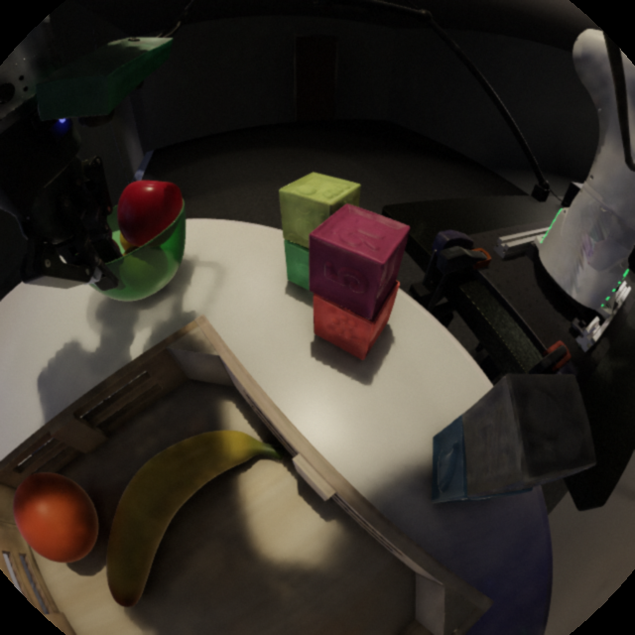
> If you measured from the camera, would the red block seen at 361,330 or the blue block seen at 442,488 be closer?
The closer one is the blue block.
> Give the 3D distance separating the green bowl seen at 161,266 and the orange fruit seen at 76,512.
Close to 0.233 m.
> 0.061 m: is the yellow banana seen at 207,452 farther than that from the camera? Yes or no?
yes
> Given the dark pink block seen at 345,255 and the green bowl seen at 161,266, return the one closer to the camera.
Pretty sure it's the dark pink block.
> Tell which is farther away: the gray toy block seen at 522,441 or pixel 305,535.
The farther one is pixel 305,535.
